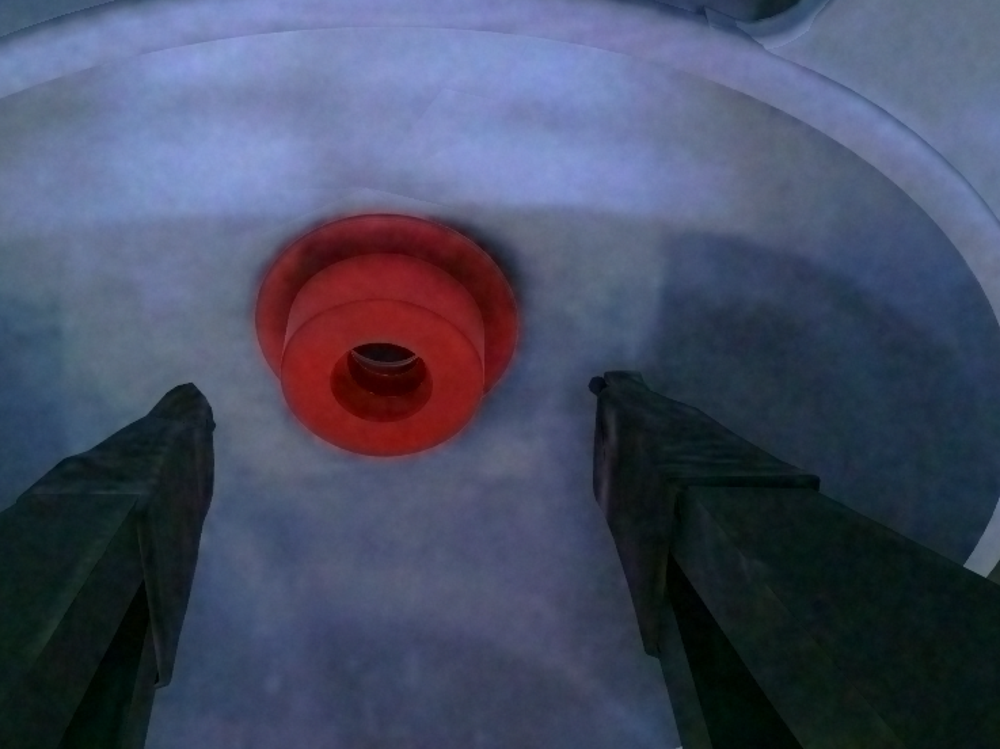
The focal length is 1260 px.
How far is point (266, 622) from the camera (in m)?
0.171
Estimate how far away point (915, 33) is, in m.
0.078
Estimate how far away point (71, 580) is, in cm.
10.0
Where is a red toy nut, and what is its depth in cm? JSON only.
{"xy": [371, 284], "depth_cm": 15.0}
